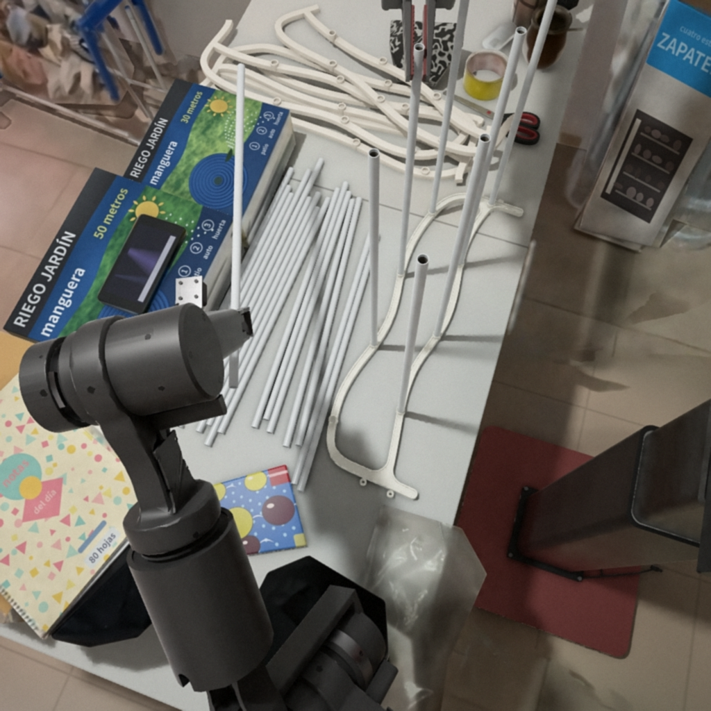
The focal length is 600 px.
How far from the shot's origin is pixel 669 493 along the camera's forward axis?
767 millimetres

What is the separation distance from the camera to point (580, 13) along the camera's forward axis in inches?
51.58

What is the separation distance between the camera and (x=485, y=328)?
1.044 meters

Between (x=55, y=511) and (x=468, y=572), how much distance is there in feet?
1.936

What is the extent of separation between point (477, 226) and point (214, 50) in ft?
2.238

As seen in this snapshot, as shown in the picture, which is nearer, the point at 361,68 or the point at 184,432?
the point at 184,432

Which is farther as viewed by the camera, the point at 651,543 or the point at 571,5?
the point at 571,5

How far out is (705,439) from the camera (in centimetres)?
68.5

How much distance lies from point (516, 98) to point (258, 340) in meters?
0.731

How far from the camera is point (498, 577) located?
1532 mm

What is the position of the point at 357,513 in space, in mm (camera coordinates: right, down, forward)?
(4, 247, 936)

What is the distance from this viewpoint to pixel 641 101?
5.093 ft

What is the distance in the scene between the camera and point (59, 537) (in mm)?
780

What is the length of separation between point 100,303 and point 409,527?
23.43 inches

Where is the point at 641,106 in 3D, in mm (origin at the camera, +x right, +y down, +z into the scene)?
(746, -650, 1564)

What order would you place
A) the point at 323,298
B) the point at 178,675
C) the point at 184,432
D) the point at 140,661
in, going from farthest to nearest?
the point at 323,298 > the point at 184,432 > the point at 140,661 > the point at 178,675

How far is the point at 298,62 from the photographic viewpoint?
1281 millimetres
